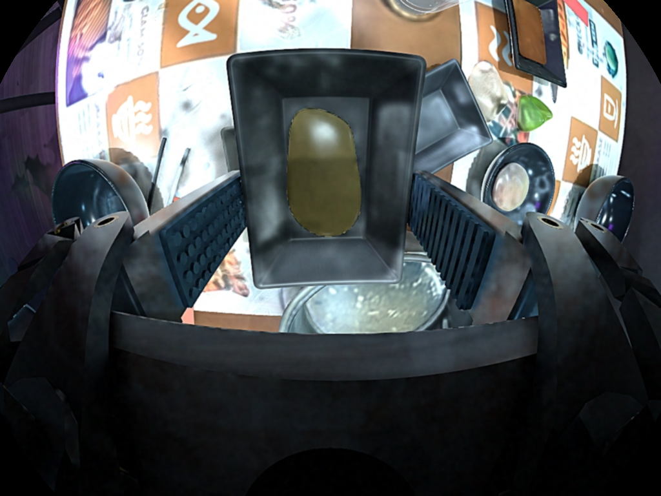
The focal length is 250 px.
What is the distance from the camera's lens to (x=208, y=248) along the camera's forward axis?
0.066 meters

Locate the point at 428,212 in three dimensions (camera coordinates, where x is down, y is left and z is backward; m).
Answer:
(-0.012, -0.033, -0.081)

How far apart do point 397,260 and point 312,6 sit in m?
0.182

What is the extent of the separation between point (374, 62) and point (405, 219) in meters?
0.061

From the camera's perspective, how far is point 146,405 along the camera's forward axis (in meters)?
0.014

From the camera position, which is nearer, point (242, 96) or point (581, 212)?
point (242, 96)

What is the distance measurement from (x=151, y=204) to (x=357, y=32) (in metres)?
0.217

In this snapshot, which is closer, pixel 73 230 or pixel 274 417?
pixel 274 417

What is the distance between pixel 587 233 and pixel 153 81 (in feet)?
0.837

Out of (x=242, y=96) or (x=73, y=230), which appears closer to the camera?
(x=73, y=230)

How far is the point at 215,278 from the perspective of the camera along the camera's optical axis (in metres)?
0.230

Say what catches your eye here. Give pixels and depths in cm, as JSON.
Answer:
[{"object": "green food", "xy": [528, 117], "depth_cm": 14.6}, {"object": "black tray", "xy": [332, 126], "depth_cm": 9.0}]

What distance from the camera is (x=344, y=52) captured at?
0.214 ft

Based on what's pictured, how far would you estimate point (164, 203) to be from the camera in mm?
189

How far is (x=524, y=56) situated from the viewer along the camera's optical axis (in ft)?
0.400

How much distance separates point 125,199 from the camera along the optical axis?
0.132 meters

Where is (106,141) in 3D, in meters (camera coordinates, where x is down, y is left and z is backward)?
(-0.097, 0.205, -0.153)

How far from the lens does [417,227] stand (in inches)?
3.66
